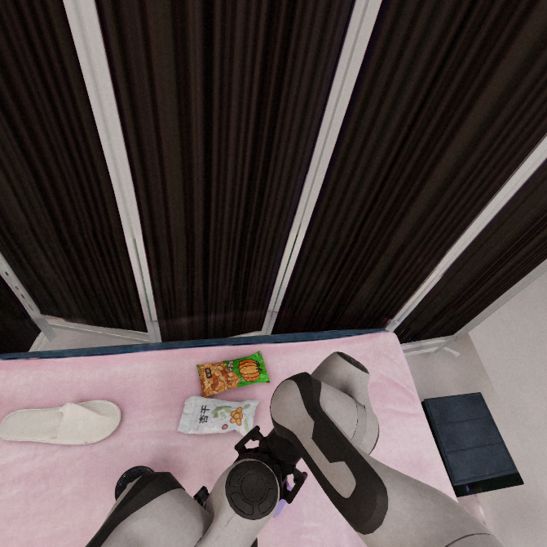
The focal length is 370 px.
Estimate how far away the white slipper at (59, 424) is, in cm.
93.5
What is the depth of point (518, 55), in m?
0.71
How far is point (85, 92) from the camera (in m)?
0.75
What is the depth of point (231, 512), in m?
0.43
